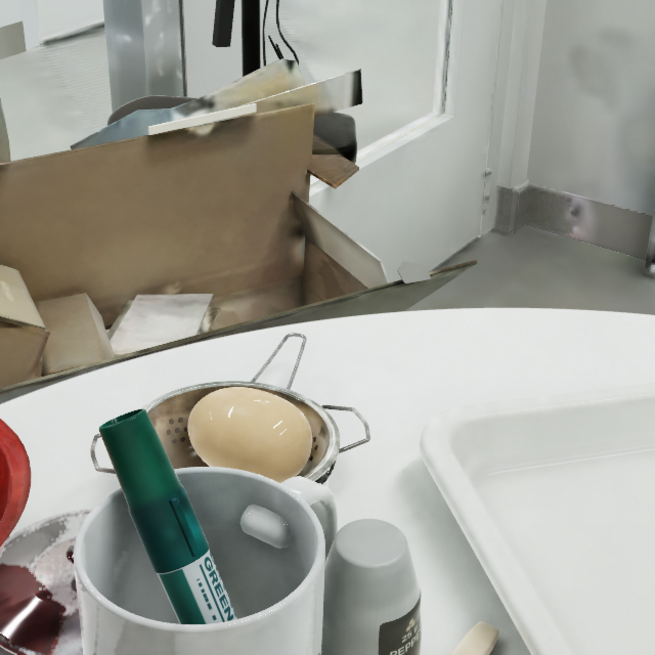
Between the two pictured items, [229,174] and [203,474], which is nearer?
[203,474]

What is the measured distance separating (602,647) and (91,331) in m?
0.540

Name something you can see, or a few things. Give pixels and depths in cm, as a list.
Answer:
- green marker [202, 606]: 39.3 cm

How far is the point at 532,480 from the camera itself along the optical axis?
561 mm

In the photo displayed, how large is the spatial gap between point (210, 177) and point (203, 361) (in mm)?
376

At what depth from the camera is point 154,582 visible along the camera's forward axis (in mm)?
433

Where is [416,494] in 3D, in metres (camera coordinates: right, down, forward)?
(0.043, 0.081, 0.558)

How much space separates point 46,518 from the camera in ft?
1.746

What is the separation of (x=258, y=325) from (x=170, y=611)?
14.42 inches

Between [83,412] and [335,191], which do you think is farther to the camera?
[335,191]

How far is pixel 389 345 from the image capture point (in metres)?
0.677

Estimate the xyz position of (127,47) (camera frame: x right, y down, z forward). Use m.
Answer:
(-0.249, -0.349, 1.436)

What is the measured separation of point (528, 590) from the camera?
457mm

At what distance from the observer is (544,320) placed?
2.311ft

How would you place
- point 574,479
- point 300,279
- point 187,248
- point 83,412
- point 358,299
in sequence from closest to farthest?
point 574,479 → point 83,412 → point 358,299 → point 187,248 → point 300,279

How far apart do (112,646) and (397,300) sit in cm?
56.8

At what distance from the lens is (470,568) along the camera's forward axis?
514 millimetres

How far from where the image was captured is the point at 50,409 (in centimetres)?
61.5
